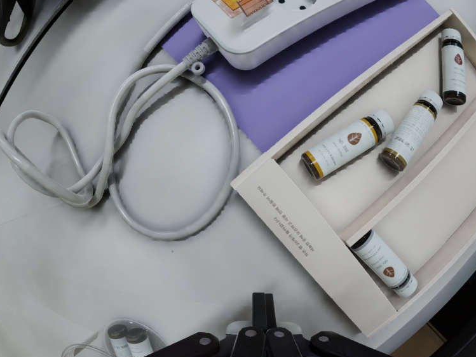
Per the wrist feed, pointing the jaws at the coiled white cable @ 37,183 needs a move up.
In the wrist camera image, the vertical offset of the bottle @ 454,51 from the gripper's pointing line is 19.9 cm up.
When the spot at pixel 106,51 and the white power strip @ 288,6 are compared by distance to the fingertips, the closer is the white power strip @ 288,6.
The lateral offset of the bottle @ 454,51 from the gripper fingertips is 18.2 cm to the right.
Right now, the spot at pixel 420,292 is 15.1 cm from the gripper tips.
In the gripper's forward direction, the gap from the tips to the coiled white cable @ 37,183 measures 1.4 cm.
With respect to the fingers, the coiled white cable @ 37,183 is located on the left.
